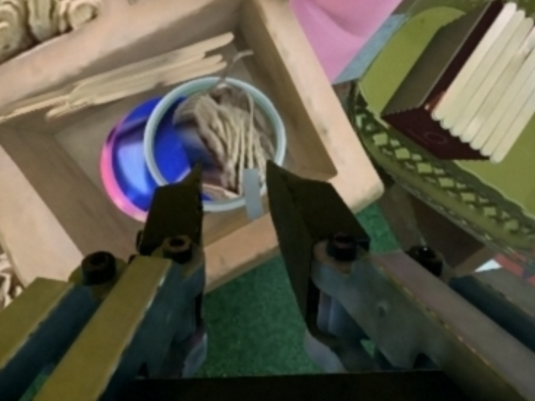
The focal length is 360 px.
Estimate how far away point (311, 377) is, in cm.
4.3
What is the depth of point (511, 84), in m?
0.282
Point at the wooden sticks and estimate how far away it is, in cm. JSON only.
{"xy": [101, 87], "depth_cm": 18.6}
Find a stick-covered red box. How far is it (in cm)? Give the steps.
Pixel: (464, 109)
Endpoints: (425, 46), (530, 118)
Size in pixels = sqrt((530 - 425)^2 + (118 - 46)^2) = 127 px
Real size: about 10.6 cm
Distance from the camera = focal length * real size / size in pixels = 360 * 10.6 / 127 = 30.0 cm
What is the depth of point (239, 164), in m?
0.198
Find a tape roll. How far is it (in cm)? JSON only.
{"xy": [196, 83], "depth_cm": 23.0}
